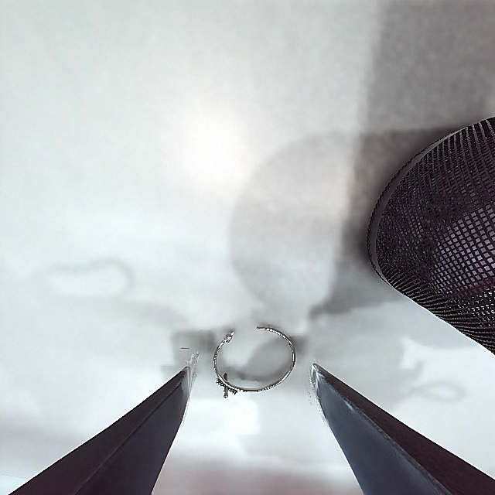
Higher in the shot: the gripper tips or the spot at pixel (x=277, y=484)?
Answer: the gripper tips
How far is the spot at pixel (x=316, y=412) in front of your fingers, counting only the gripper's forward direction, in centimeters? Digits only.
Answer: 2.3
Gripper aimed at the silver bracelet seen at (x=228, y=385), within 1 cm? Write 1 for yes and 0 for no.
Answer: 0
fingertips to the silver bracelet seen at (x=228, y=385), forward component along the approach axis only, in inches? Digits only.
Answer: 0.3
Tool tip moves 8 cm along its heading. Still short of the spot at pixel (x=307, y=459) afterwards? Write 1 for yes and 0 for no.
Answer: 0
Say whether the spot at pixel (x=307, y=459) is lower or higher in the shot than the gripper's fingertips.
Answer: lower
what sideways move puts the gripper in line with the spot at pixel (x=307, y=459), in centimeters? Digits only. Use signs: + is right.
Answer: 5.2
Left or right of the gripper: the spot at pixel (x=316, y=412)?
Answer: right
